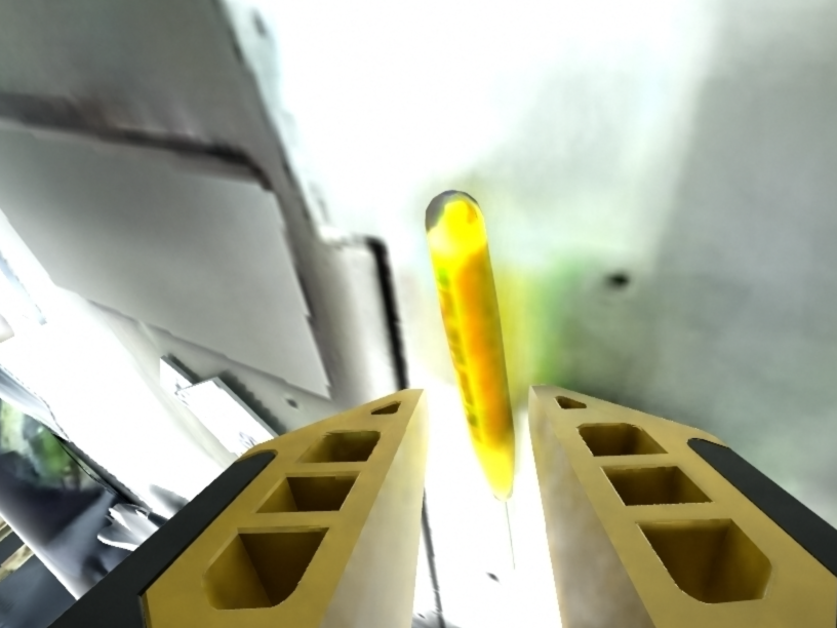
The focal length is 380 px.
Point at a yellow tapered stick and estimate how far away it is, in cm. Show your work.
Position in the image: (482, 357)
Opposite edges: (457, 384), (507, 375)
Apparent size = √((507 − 457)² + (384 − 375)²) = 51 px
Physical size ≈ 1.1 cm
Depth = focal length × physical size / apparent size = 380 × 1.1 / 51 = 8.2 cm
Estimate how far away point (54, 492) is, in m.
0.418
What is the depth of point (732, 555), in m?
0.044
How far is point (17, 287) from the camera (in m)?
0.200
